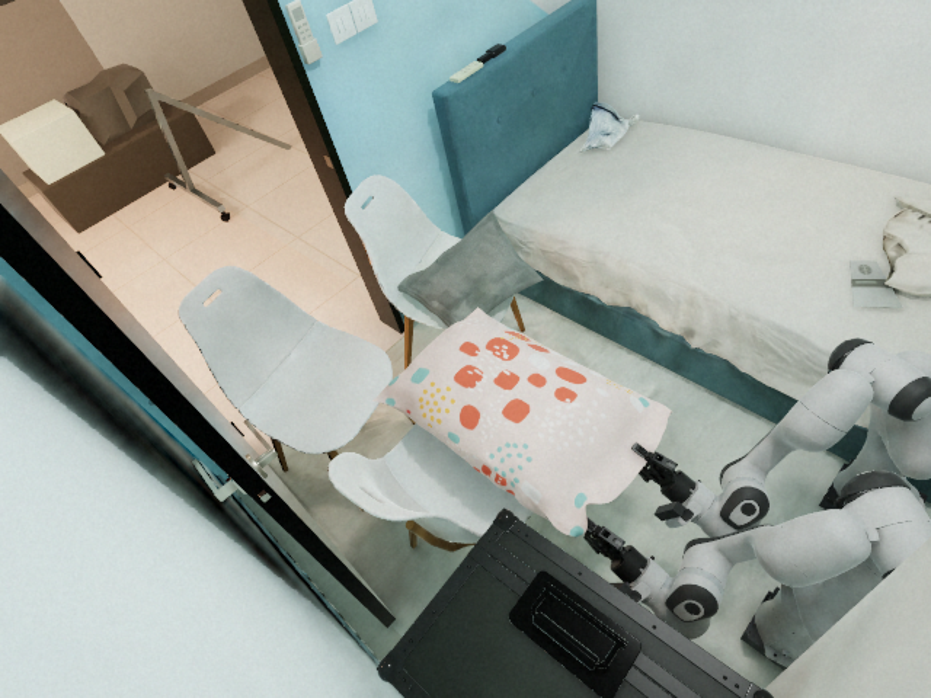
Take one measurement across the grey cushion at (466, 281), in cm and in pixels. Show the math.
Actual span ≈ 36.2 cm
Edge pixels: (429, 309), (513, 248)
Apparent span = sqrt((513 - 429)^2 + (309 - 248)^2) = 104 px
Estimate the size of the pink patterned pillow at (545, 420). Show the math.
Actual span ≈ 63.7 cm
Edge pixels: (432, 342), (631, 481)
Apparent span = sqrt((631 - 432)^2 + (481 - 342)^2) = 243 px
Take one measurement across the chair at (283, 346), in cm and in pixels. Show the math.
Actual span ≈ 68.3 cm
Edge pixels: (222, 267), (354, 437)
Apparent span = sqrt((354 - 222)^2 + (437 - 267)^2) = 215 px
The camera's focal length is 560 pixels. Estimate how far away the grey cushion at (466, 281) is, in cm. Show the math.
Distance = focal length * actual span / apparent span = 560 * 36.2 / 104 = 194.9 cm
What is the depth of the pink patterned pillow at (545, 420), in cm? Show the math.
Distance = focal length * actual span / apparent span = 560 * 63.7 / 243 = 146.8 cm
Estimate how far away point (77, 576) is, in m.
0.385
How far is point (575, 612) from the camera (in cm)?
89.2
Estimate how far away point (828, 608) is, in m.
1.150
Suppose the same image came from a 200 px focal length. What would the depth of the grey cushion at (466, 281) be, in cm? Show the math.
Distance = focal length * actual span / apparent span = 200 * 36.2 / 104 = 69.6 cm
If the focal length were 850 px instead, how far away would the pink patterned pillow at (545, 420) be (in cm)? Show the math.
Distance = focal length * actual span / apparent span = 850 * 63.7 / 243 = 222.8 cm
